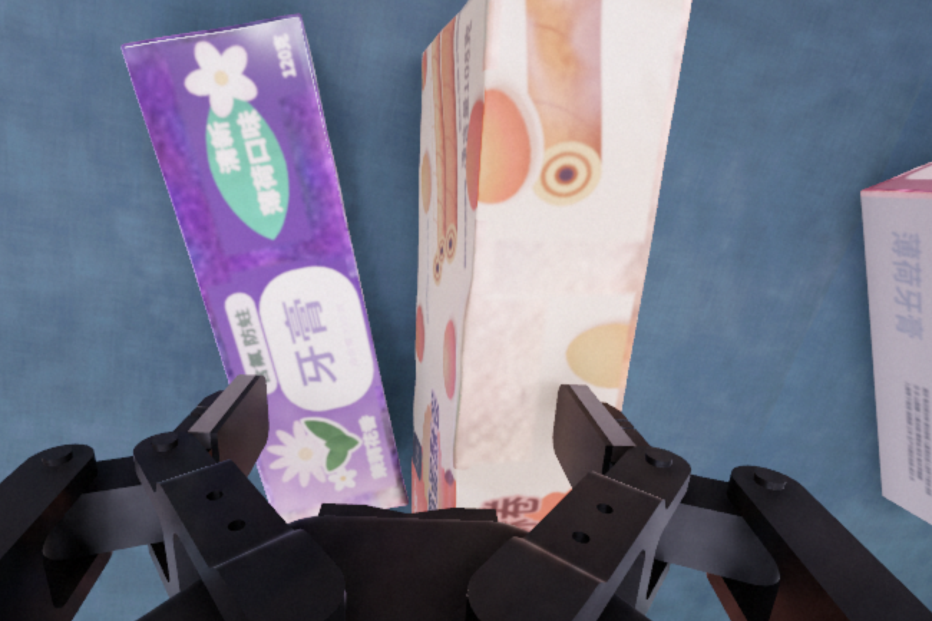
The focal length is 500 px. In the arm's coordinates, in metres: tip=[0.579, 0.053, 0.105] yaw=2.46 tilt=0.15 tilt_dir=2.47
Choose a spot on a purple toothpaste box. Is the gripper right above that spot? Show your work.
Purple toothpaste box: at (235, 155)
Going straight down, the gripper lands at: (385, 323)
Error right in the image ≈ -0.054 m
Error up in the image ≈ 0.071 m
Image right, in the arm's axes = (cos(yaw), sin(yaw)) = (cos(2.46), sin(2.46)) = (-0.777, 0.630)
Image up, in the arm's axes = (-sin(yaw), cos(yaw)) = (-0.630, -0.777)
Move = error right · image right + error up · image up = -0.054 · (-0.777, 0.630) + 0.071 · (-0.630, -0.777) = (-0.003, -0.089) m
New position = tip + move = (0.579, 0.053) + (-0.003, -0.089) = (0.576, -0.036) m
Distance to move = √((-0.003)² + (-0.089)²) = 0.089 m
Lined up (within 0.02 m)? 0.089 ≥ 0.02, so no
